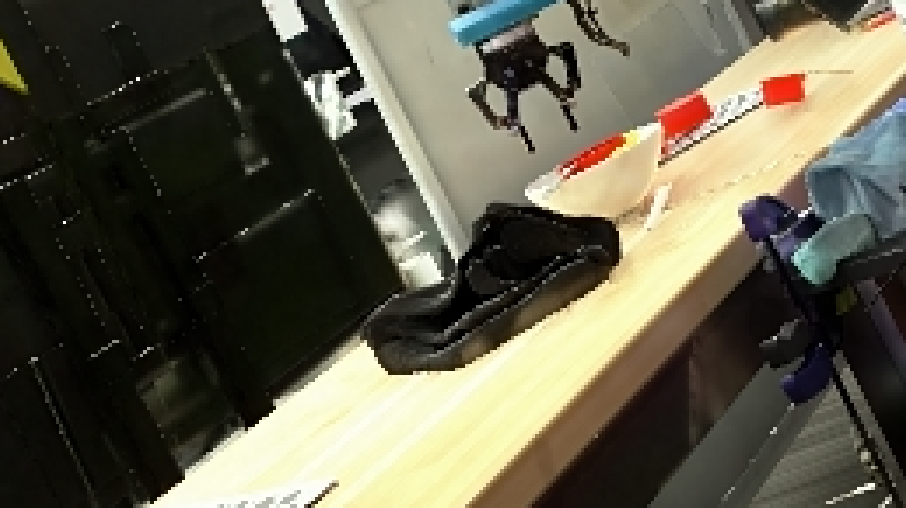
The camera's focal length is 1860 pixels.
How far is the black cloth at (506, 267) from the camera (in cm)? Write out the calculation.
Actual size ≈ 25.9 cm
Edges: (370, 348), (592, 217)
Size in the image = sqrt((592 - 370)^2 + (348 - 217)^2) = 258 px
Depth = focal length * actual size / size in the image = 1860 * 25.9 / 258 = 186.7 cm
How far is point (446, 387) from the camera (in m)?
1.691
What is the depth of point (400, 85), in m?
2.668
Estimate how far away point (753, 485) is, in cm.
307.1
